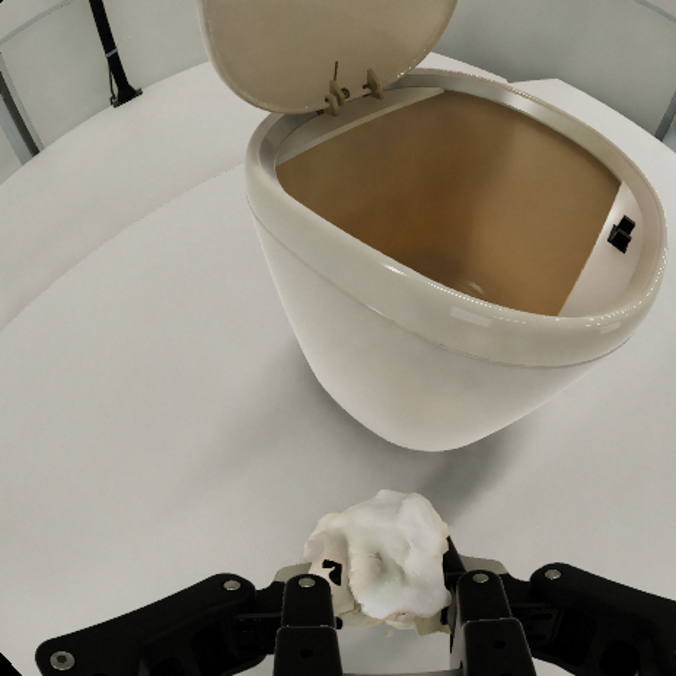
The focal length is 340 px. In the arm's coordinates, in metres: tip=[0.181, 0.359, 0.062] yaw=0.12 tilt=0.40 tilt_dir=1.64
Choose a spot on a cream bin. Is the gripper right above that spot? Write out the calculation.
Cream bin: at (362, 200)
Spot straight below the gripper: (381, 536)
Gap right in the picture ≈ -0.011 m
Gap up in the picture ≈ 0.167 m
Picture right, in the arm's axes = (cos(yaw), sin(yaw)) = (cos(0.12), sin(0.12)) = (0.993, 0.120)
Picture up, in the arm's axes = (-sin(yaw), cos(yaw)) = (-0.120, 0.993)
Move = gap right * picture right + gap up * picture up = -0.011 * (0.993, 0.120) + 0.167 * (-0.120, 0.993) = (-0.031, 0.165) m
Target = tip + move = (0.181, 0.359) + (-0.031, 0.165) = (0.150, 0.524) m
Distance to move = sqrt((-0.031)^2 + 0.165^2) = 0.168 m
Lined up (within 0.02 m)? 0.168 >= 0.02, so no
